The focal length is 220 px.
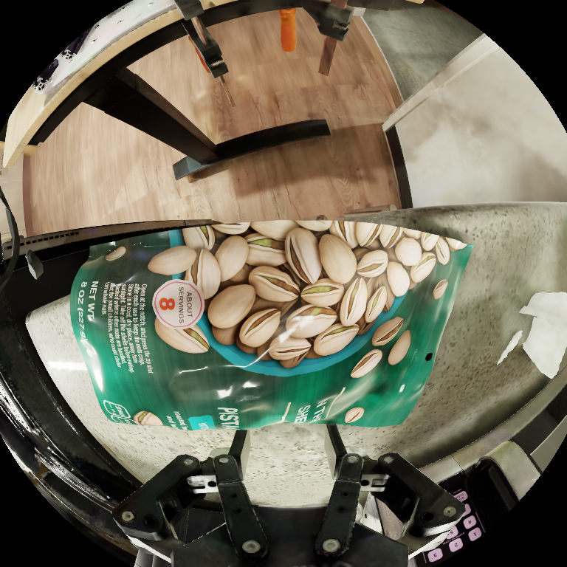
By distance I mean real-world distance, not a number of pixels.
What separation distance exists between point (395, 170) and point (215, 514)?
4.070 ft

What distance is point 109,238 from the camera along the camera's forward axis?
0.324 metres

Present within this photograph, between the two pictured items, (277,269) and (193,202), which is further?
(193,202)

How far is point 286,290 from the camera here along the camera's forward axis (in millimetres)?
74

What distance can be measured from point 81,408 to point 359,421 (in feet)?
1.011

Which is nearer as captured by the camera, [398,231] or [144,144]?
[398,231]

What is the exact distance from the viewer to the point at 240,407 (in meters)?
0.081

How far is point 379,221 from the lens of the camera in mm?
104

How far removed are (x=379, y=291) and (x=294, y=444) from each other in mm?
145

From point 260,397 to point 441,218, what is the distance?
0.130 meters

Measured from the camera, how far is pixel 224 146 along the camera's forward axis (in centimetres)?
72.0

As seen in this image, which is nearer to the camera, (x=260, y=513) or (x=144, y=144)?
(x=260, y=513)

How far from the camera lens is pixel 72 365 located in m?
0.136

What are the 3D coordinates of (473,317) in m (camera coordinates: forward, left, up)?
(0.114, -0.134, -0.024)

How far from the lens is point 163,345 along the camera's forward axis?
2.64 inches

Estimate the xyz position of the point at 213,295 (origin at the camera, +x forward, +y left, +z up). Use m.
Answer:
(0.071, 0.023, -0.004)

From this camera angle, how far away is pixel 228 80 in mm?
733

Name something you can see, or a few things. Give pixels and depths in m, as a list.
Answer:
- white scrap (533, 304): 0.105 m
- green packet (246, 297): 0.072 m
